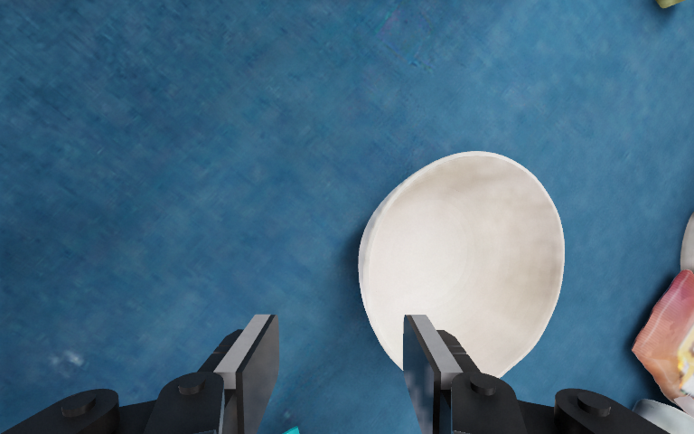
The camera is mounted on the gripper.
- How far must the arm move sideways so the gripper is aligned with point (329, 13)?
- 0.008 metres left
- Lining up with point (693, 429) — what's the left/right and up/down move for the gripper?
- 0.265 metres right, 0.134 metres down
- How far from the camera would you say point (329, 13) is?
- 0.194 metres
- Sideways adjustment for point (219, 312)?
- 0.069 metres left
- Would the jaws have to travel up or down in the wrist-cam image to be aimed directly at point (329, 13)?
- up
